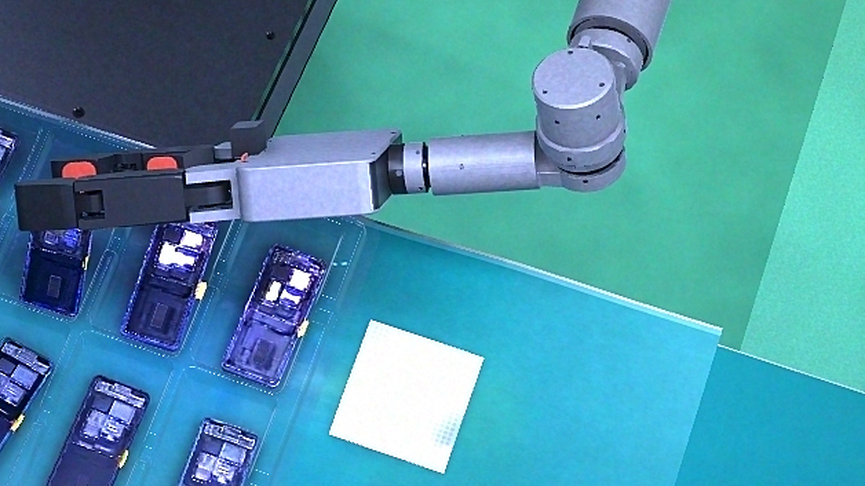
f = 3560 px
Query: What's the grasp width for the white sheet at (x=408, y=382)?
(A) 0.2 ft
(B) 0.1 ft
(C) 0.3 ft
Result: C
